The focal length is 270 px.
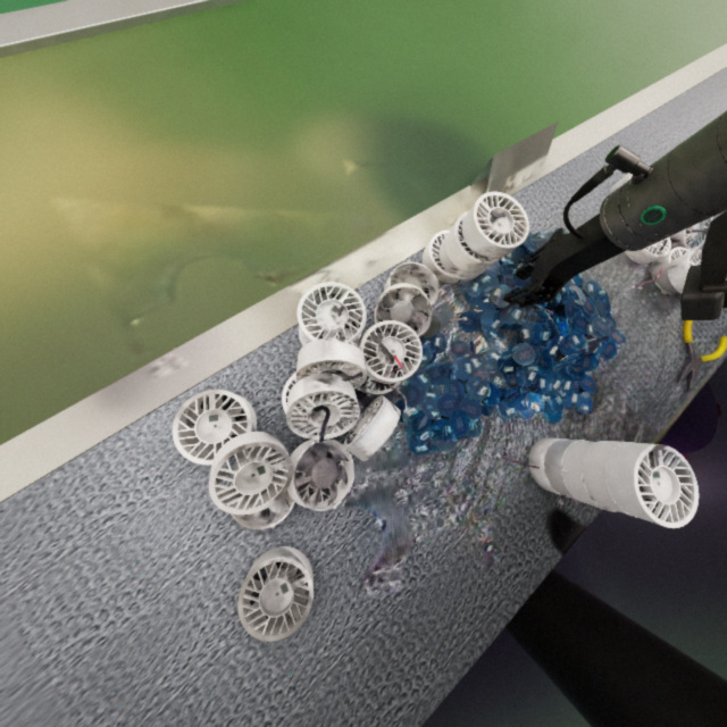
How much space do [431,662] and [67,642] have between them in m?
0.381

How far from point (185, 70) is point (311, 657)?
0.828 m

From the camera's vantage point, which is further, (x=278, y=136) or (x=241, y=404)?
(x=278, y=136)

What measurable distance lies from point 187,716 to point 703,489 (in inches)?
83.40

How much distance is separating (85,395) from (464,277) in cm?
50.3

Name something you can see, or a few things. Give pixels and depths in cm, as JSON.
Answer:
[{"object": "fan housing", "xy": [628, 469], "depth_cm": 25.8}, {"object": "yellow handled pliers", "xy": [691, 370], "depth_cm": 45.6}]

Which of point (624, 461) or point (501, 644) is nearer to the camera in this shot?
point (624, 461)

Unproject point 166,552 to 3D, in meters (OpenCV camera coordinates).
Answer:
(-0.215, 0.206, 0.290)

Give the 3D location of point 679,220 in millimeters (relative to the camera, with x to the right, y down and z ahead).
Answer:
(232, -104, 195)

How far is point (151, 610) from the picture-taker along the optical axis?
0.278 m

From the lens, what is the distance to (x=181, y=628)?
279 mm

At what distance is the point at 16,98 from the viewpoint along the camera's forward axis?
36.8cm

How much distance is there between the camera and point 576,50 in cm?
60.3

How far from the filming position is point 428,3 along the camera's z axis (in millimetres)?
550

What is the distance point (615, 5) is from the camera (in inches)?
26.24

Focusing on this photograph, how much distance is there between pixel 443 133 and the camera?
0.487 m

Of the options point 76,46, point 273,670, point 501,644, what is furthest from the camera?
point 501,644

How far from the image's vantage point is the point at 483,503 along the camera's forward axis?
0.358 m
